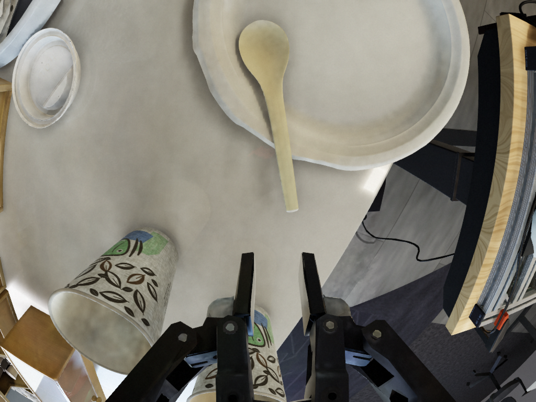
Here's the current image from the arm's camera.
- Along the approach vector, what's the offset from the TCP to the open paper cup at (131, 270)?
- About 0.6 in.
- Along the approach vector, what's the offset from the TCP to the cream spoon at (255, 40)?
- About 4.6 in.
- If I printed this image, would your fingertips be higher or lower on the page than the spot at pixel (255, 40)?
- Lower.
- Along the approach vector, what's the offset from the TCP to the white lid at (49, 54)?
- About 4.8 in.
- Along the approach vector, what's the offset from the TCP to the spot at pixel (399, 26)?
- About 5.0 in.
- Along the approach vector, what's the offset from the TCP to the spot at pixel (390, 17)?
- About 5.0 in.
